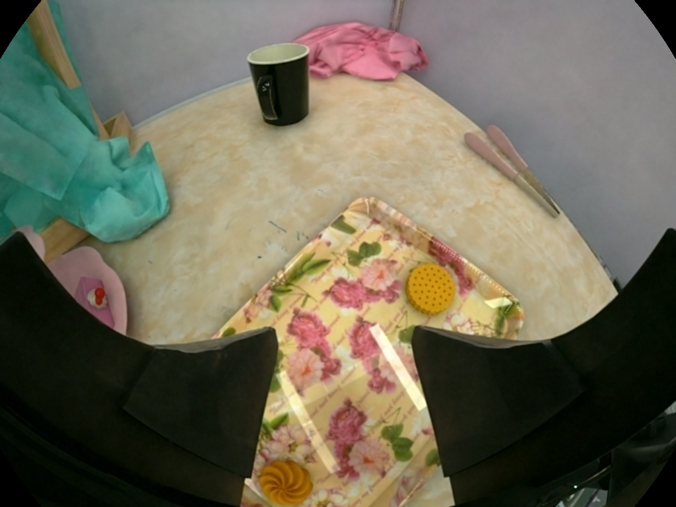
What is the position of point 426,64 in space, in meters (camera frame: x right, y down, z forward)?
(0.189, -0.406, 0.456)

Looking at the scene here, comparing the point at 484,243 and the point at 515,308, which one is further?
the point at 484,243

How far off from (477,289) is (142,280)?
35.2cm

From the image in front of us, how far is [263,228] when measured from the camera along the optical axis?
27.4cm

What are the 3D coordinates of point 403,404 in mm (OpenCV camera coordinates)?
(53, 123, 191)

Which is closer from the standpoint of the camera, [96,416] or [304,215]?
[96,416]

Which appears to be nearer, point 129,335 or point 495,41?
point 129,335

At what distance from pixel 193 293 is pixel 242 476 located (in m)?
0.207

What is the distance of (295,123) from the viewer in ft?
1.186

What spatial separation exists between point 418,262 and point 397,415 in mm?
143

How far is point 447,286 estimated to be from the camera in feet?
0.752

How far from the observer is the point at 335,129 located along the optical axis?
359mm

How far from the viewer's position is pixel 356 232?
27.0 centimetres

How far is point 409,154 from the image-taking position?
0.337 m

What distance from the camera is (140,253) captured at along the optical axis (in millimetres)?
257

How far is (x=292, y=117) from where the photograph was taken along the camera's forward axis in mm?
350

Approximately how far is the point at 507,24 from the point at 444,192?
359mm

